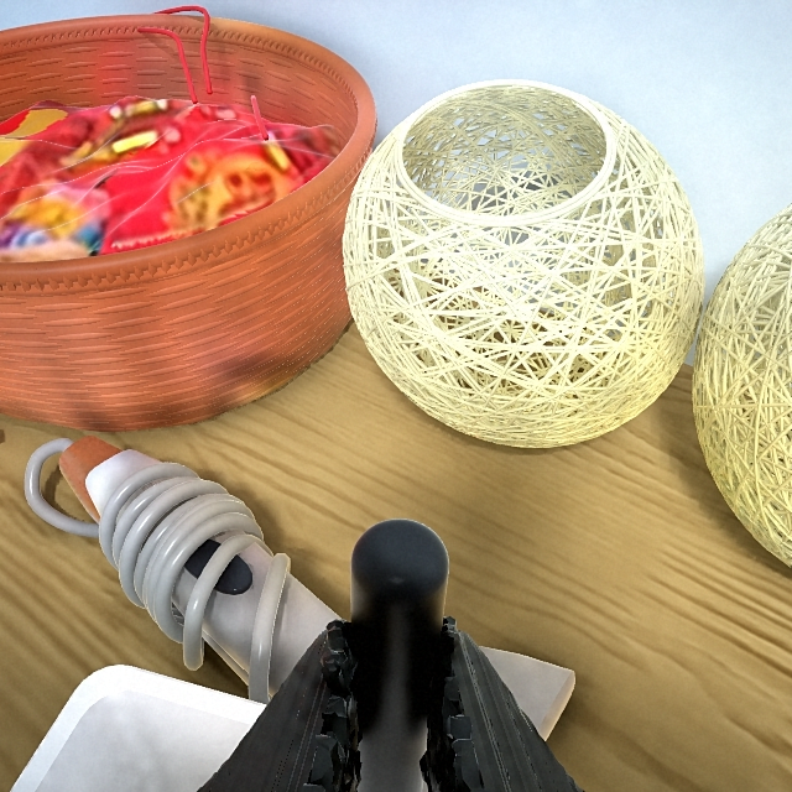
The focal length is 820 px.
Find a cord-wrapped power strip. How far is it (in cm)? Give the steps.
Position in the image: (152, 506)
Edge pixels: (128, 599), (234, 496)
Span in pixels = √((234 - 128)² + (599 - 496)²) = 148 px
Physical span ≈ 4.6 cm
Depth = focal length × physical span / span in pixels = 820 × 4.6 / 148 = 25.5 cm
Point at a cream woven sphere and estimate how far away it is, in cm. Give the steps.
Position in the image: (655, 360)
Edge pixels: (391, 132), (657, 398)
Span in pixels = √((657 - 391)² + (398 - 132)²) = 376 px
Physical span ≈ 12.7 cm
Depth = focal length × physical span / span in pixels = 820 × 12.7 / 376 = 27.7 cm
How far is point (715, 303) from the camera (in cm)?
26.5
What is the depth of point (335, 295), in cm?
35.6
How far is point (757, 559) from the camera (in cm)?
28.6
